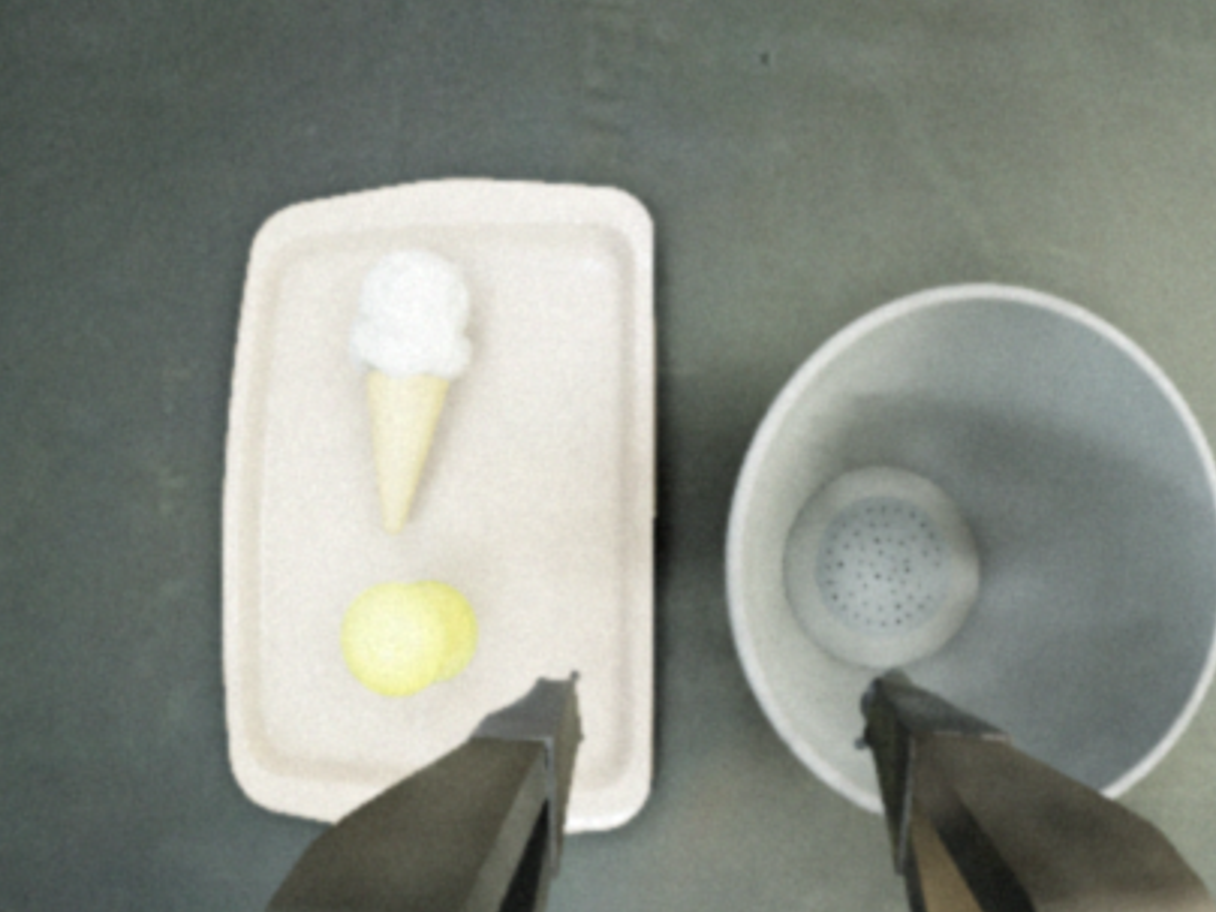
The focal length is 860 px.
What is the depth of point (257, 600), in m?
0.27
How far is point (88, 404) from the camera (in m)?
0.28
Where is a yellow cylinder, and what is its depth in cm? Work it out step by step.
Pixel: (401, 633)
Edge pixels: (409, 583), (409, 695)
Size in pixels = 695 - 583 = 112 px
Physical size ~ 3.2 cm
Distance = focal length * physical size / size in pixels = 860 * 3.2 / 112 = 24.6 cm
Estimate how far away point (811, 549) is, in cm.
28.3
